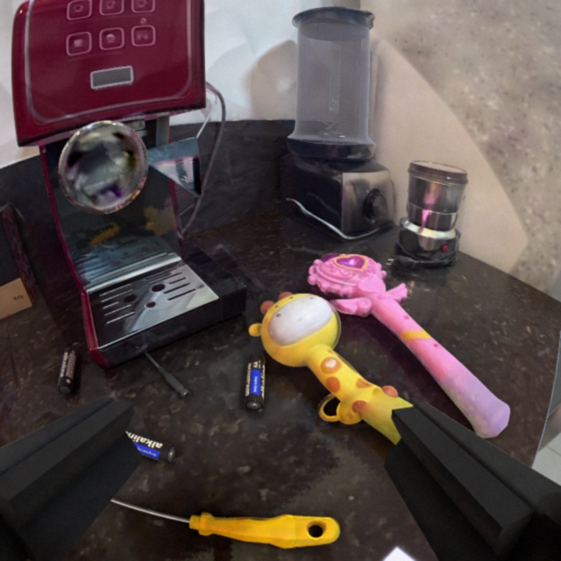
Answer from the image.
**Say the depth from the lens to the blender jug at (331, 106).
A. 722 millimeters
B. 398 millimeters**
B. 398 millimeters

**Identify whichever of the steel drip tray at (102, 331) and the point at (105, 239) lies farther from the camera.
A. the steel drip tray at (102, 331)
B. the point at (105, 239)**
B. the point at (105, 239)

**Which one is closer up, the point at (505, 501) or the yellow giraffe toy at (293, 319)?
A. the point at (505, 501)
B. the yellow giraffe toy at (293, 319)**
A. the point at (505, 501)

